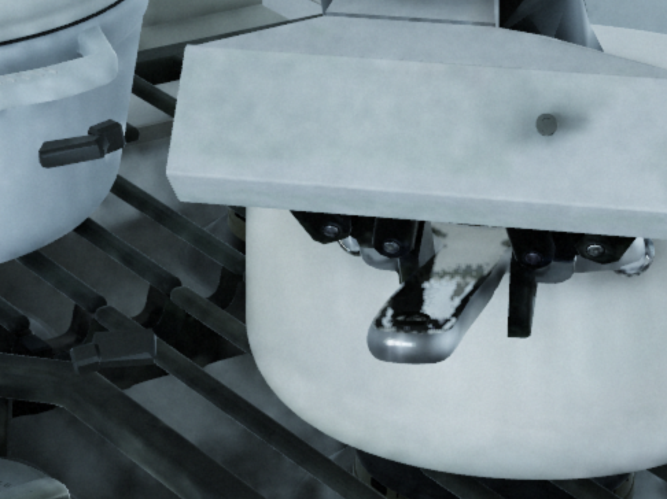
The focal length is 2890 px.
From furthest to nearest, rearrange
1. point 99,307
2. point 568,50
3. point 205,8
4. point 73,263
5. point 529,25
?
point 205,8 → point 73,263 → point 99,307 → point 529,25 → point 568,50

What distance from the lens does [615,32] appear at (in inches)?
43.60

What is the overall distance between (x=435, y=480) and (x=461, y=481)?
0.046 feet

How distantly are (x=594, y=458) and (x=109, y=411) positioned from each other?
0.20 meters

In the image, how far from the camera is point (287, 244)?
3.244 feet

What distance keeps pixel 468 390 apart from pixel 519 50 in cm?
25.9

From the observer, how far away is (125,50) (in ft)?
3.91

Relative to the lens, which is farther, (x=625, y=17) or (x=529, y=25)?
(x=625, y=17)

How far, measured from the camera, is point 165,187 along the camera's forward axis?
1.42 metres

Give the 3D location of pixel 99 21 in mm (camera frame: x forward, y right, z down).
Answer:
(1154, -93, -91)

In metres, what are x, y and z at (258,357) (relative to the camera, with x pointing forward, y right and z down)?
(1.025, -0.026, 0.038)

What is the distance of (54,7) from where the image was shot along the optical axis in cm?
113.7

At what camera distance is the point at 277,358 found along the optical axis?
1007 millimetres

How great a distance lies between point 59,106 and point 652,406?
0.31 meters

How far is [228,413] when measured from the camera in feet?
3.55

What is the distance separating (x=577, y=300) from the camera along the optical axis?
947mm
